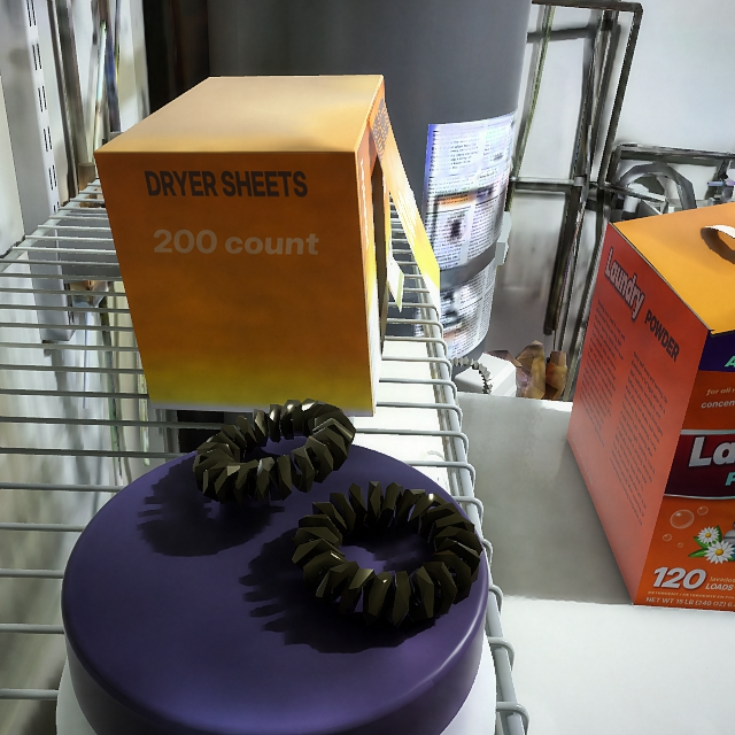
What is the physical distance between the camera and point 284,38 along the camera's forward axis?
971mm

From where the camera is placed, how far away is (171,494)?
0.181 meters

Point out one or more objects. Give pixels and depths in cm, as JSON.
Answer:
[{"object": "coiled hair tie", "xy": [224, 465], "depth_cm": 17.1}, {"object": "orange dryer sheet box", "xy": [261, 182], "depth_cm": 30.6}]

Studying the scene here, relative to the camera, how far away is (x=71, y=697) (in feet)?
0.519

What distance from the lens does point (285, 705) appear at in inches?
5.21

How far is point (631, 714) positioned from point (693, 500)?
0.178 m

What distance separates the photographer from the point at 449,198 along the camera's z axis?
3.526 ft

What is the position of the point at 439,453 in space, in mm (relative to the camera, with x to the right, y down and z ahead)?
(70, 83, 758)

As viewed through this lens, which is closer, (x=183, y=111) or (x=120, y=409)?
(x=183, y=111)

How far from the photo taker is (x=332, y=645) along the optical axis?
0.144m

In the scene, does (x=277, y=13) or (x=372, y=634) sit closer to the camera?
(x=372, y=634)

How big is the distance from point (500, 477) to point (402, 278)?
1.424ft

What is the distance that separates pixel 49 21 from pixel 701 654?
798mm

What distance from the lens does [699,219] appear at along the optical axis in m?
0.791

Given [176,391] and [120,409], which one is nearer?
[176,391]

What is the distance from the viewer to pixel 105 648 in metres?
0.141

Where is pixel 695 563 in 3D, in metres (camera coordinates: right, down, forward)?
(0.286, 0.171, 0.679)

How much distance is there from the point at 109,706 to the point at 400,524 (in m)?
0.067
